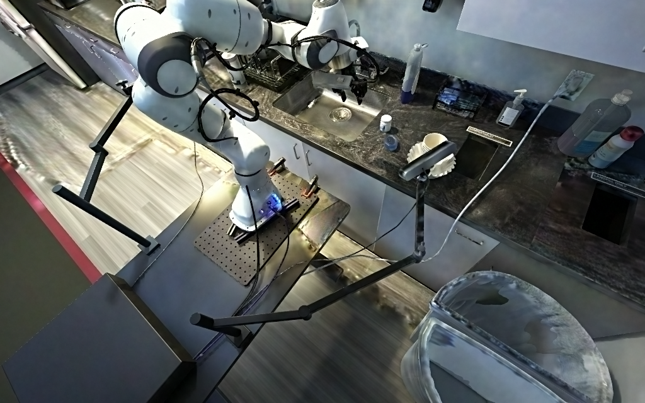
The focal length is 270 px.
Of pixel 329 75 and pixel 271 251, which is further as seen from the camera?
pixel 271 251

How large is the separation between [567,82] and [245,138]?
3.967 ft

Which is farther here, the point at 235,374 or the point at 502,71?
the point at 235,374

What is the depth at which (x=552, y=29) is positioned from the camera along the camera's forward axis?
69.2cm

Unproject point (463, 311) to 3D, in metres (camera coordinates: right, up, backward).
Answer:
(0.665, -0.519, -1.273)

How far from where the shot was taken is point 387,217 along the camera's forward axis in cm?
134.8

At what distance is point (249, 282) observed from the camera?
977 millimetres

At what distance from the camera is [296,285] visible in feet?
5.70

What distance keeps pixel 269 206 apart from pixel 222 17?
0.65 m

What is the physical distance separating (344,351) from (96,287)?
120.6 cm

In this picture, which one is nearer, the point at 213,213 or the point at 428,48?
the point at 213,213

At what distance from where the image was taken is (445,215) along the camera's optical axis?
1.05 m

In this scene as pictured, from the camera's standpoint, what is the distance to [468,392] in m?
1.31

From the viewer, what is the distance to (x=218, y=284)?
993 mm

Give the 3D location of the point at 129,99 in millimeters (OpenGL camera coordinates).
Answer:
(-748, 394, -1044)

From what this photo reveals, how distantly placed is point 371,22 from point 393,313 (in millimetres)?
1579

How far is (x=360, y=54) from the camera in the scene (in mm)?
817

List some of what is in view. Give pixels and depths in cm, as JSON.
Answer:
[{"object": "hand gel pump bottle", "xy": [509, 111], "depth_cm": 113.1}, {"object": "dish soap bottle", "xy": [411, 80], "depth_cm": 122.3}, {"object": "large bottle", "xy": [584, 137], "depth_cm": 100.2}]
